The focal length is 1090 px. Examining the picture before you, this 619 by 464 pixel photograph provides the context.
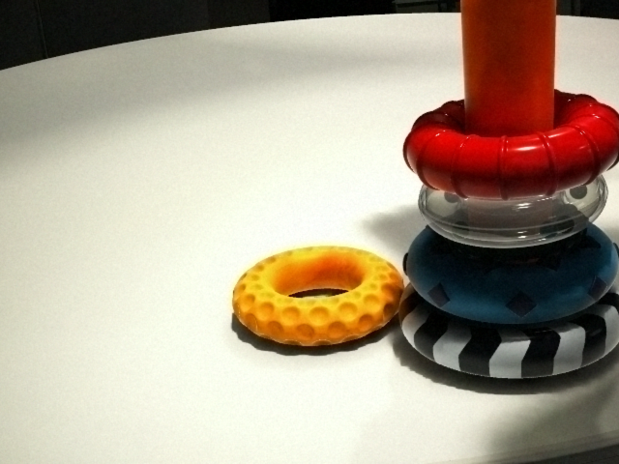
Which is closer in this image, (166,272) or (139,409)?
(139,409)

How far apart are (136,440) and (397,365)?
0.125 m

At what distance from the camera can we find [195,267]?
0.630 metres

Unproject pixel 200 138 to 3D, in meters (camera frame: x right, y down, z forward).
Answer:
(-0.086, -0.074, 0.863)

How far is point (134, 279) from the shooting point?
62.0 centimetres

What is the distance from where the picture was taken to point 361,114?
89.0 centimetres

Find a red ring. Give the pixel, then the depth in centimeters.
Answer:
(476, 174), 44.7 centimeters

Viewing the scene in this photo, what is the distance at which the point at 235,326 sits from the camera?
1.828 ft

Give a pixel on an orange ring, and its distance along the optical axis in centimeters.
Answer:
(351, 311), 52.2 centimeters

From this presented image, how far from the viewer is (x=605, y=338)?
1.577ft

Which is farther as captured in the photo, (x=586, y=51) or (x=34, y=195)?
(x=586, y=51)

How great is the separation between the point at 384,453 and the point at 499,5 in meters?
0.188

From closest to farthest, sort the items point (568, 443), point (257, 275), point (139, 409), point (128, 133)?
point (568, 443)
point (139, 409)
point (257, 275)
point (128, 133)

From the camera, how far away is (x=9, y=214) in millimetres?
737

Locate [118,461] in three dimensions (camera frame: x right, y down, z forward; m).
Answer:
(-0.079, 0.095, 0.451)

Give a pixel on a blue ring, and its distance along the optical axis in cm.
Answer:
(448, 286), 47.8 cm

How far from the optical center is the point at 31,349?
1.806ft

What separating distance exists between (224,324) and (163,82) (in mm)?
525

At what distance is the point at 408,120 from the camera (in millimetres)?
865

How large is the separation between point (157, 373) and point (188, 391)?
2.5 cm
